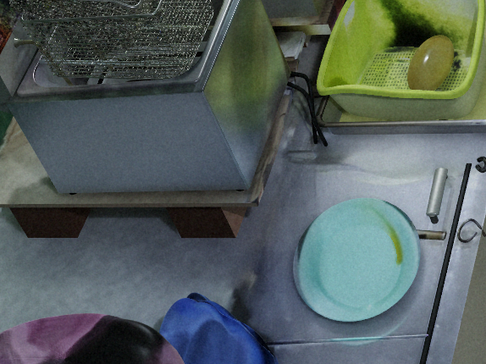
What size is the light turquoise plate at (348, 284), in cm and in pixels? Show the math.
Real span ≈ 21.8 cm
Edges: (309, 307), (403, 212)
Apparent span = sqrt((403 - 309)^2 + (307 - 212)^2) = 134 px
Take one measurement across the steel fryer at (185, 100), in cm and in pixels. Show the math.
Real span ≈ 43.8 cm
Edges: (39, 161), (286, 59)
Apparent span = sqrt((286 - 39)^2 + (161 - 59)^2) = 267 px
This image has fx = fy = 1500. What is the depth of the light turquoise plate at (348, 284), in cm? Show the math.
Depth = focal length * real span / apparent span = 1500 * 21.8 / 134 = 244.0 cm
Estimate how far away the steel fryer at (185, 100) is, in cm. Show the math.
Depth = focal length * real span / apparent span = 1500 * 43.8 / 267 = 246.1 cm
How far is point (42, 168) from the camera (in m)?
2.586
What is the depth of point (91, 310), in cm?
243.5
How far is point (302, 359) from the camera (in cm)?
223.0
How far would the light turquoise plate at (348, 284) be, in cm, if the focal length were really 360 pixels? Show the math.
Depth = focal length * real span / apparent span = 360 * 21.8 / 134 = 58.6 cm
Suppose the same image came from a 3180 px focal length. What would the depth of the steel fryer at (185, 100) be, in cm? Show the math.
Depth = focal length * real span / apparent span = 3180 * 43.8 / 267 = 521.7 cm
